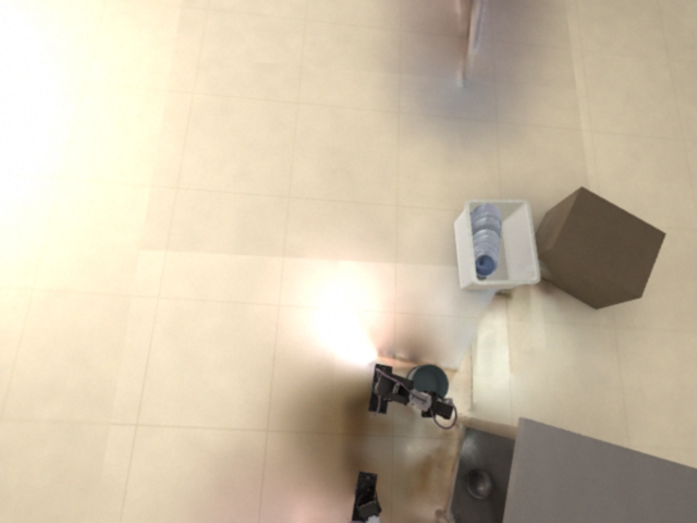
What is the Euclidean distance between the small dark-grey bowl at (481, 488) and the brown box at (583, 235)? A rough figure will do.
4 ft.
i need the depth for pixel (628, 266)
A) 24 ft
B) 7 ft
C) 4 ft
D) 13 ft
B) 7 ft
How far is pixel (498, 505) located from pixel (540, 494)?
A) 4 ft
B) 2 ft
B) 2 ft
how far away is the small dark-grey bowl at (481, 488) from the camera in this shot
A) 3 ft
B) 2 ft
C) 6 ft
C) 6 ft
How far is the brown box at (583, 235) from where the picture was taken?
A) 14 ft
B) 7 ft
B) 7 ft
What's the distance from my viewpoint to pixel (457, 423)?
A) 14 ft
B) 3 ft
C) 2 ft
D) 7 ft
D) 7 ft
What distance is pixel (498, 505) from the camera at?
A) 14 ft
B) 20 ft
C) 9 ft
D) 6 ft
D) 6 ft
